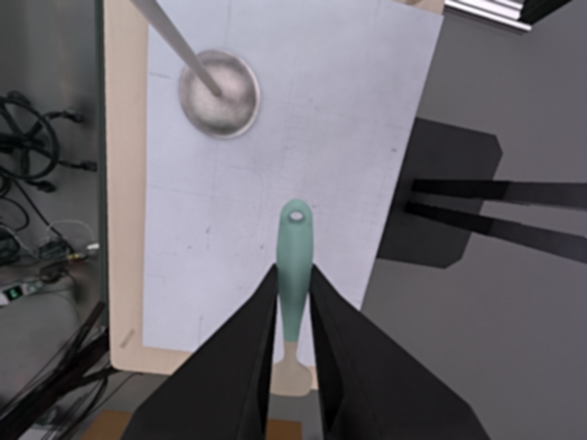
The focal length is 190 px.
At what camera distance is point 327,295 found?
0.071 meters

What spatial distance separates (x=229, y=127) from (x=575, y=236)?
66.4cm

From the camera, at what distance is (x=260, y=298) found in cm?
6.9

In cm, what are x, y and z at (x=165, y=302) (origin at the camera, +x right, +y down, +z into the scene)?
(-29.6, 19.0, 44.4)

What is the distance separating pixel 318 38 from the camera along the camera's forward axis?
1.125 ft

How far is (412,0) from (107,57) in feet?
1.867

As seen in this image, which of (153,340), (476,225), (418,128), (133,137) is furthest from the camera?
(418,128)

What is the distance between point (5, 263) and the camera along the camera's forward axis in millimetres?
997

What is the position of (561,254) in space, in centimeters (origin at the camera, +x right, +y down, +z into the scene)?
(50.6, 6.5, 36.1)

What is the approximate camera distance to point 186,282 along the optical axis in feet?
1.429

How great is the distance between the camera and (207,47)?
0.339 meters

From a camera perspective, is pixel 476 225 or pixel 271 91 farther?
pixel 476 225

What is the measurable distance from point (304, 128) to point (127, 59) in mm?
351

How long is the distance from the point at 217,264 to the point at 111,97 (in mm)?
383

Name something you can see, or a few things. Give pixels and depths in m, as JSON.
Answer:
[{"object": "green handled cream spatula", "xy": [299, 257], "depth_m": 0.091}, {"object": "metal utensil stand", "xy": [227, 103], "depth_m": 0.341}]

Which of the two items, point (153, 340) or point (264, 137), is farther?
point (153, 340)

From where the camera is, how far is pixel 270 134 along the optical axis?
37.4 centimetres

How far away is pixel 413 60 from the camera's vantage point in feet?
1.170
